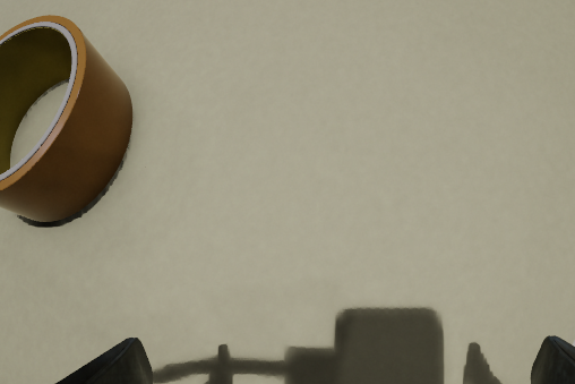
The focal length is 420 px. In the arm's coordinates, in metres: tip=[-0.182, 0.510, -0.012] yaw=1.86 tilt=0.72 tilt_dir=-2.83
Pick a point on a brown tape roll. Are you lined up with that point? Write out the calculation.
Brown tape roll: pixel (80, 134)
Spot straight below the gripper: (340, 347)
Error right in the image ≈ -0.104 m
Error up in the image ≈ 0.080 m
Image right, in the arm's axes = (cos(yaw), sin(yaw)) = (cos(1.86), sin(1.86)) = (-0.285, 0.958)
Image up, in the arm's axes = (-sin(yaw), cos(yaw)) = (-0.958, -0.285)
Move = error right * image right + error up * image up = -0.104 * (-0.285, 0.958) + 0.080 * (-0.958, -0.285) = (-0.047, -0.122) m
Target = tip + move = (-0.182, 0.510) + (-0.047, -0.122) = (-0.229, 0.388) m
Length of the move = sqrt((-0.047)^2 + (-0.122)^2) = 0.131 m
Lined up (within 0.02 m)? 0.131 >= 0.02, so no
